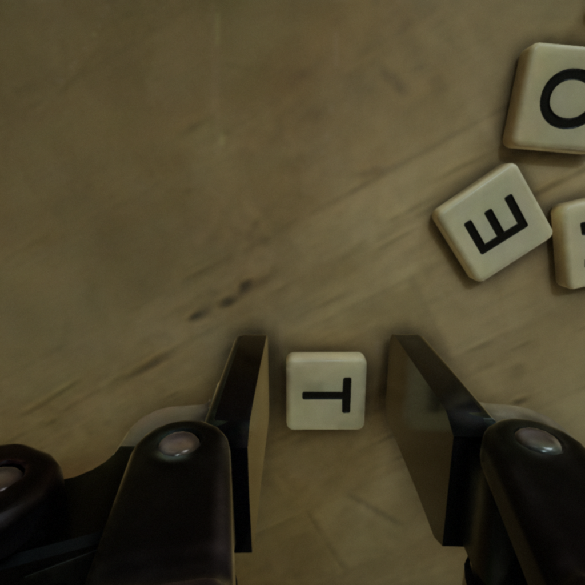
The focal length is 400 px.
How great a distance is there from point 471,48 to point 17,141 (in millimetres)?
96

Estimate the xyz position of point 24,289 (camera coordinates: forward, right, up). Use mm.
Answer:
(93, -63, 1)

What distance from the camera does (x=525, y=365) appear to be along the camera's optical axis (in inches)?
3.86

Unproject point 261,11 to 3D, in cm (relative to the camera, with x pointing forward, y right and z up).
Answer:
(7.9, -0.6, 5.6)

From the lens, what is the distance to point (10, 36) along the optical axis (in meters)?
0.080

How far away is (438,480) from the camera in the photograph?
6.2 centimetres

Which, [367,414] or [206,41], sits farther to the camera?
[367,414]

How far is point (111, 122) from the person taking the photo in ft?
0.276

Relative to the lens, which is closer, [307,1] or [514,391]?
[307,1]

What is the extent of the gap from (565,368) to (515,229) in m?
0.040

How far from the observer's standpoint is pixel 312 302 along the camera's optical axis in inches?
3.70

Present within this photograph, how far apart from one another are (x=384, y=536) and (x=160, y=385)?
0.074 meters

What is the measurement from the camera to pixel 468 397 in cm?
6.3

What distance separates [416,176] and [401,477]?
0.077 m

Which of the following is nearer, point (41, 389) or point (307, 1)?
point (307, 1)

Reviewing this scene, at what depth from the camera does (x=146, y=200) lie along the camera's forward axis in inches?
3.48

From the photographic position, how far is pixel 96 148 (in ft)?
0.281
